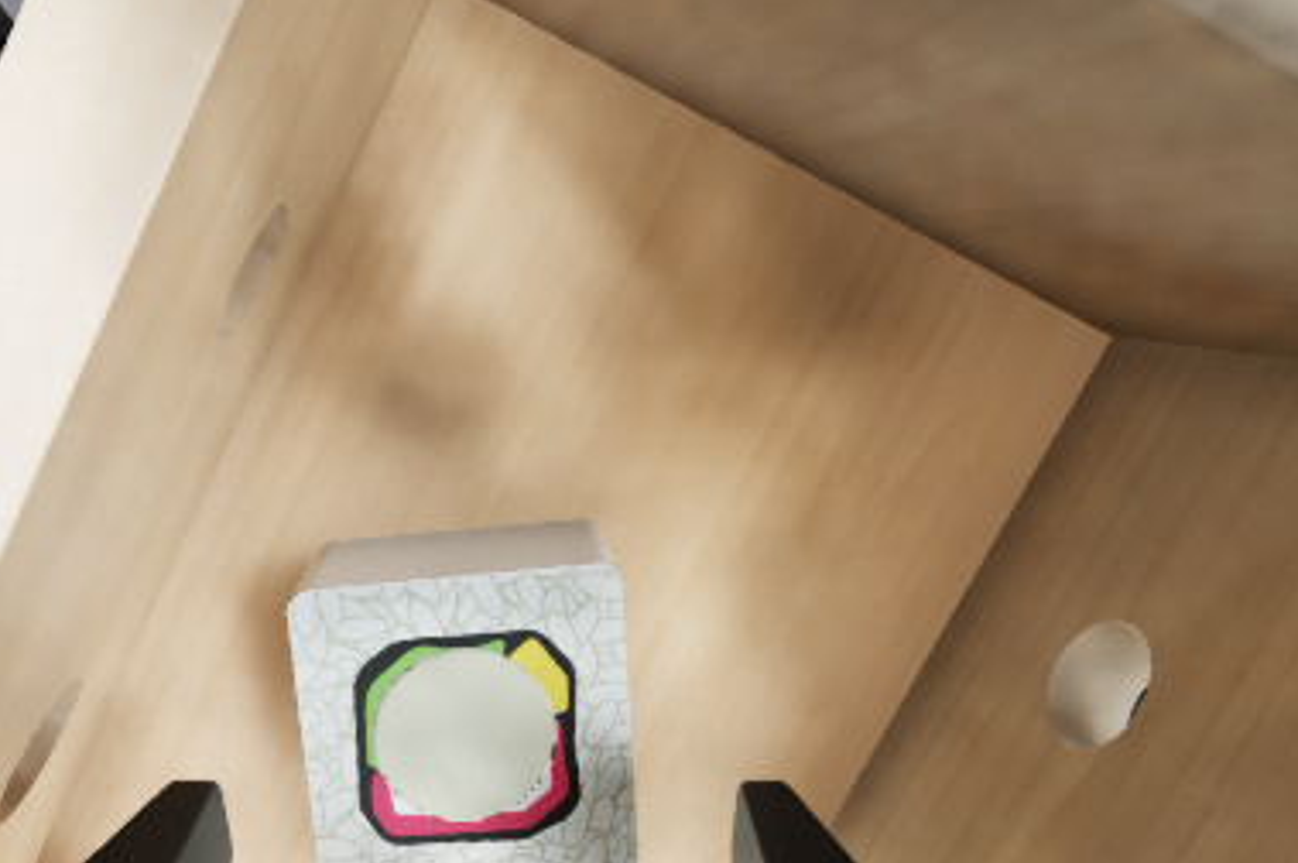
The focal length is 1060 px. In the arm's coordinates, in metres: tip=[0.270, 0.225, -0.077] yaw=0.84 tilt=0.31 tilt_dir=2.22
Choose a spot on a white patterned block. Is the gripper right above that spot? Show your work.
White patterned block: at (419, 686)
Where the gripper would land: (481, 728)
Error right in the picture ≈ -0.007 m
Error up in the picture ≈ 0.005 m
Picture right, in the arm's axes = (cos(yaw), sin(yaw)) = (cos(0.84), sin(0.84)) = (0.667, 0.745)
Picture up, in the arm's axes = (-sin(yaw), cos(yaw)) = (-0.745, 0.667)
Move = error right × picture right + error up × picture up = -0.007 × (0.667, 0.745) + 0.005 × (-0.745, 0.667) = (-0.008, -0.002) m
New position = tip + move = (0.270, 0.225) + (-0.008, -0.002) = (0.262, 0.223) m
Length of the move = √((-0.008)² + (-0.002)²) = 0.008 m
Lined up (within 0.02 m)? 0.008 < 0.02, so yes
